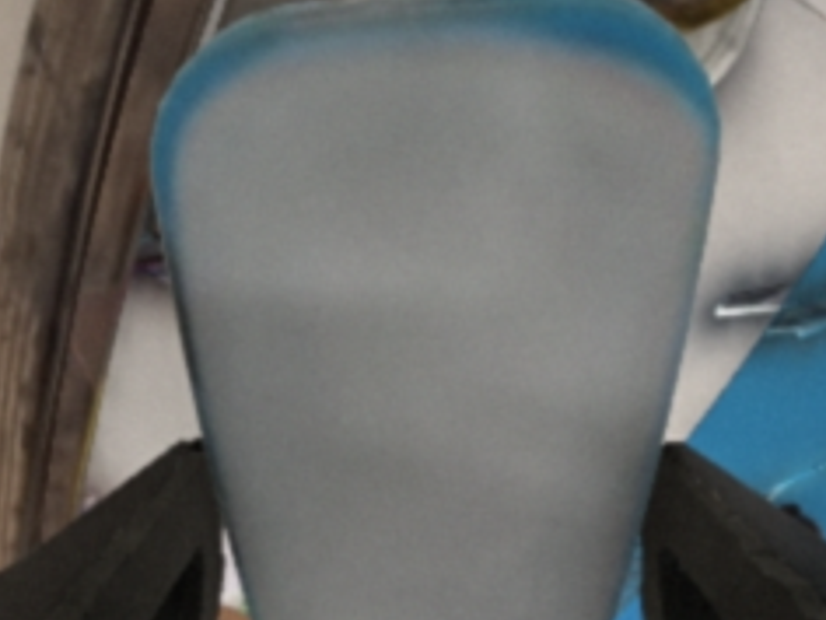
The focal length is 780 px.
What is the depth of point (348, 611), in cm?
10.0
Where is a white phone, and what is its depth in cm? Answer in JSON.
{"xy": [512, 239], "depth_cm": 7.1}
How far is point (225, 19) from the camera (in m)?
0.141
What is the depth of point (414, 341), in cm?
7.7
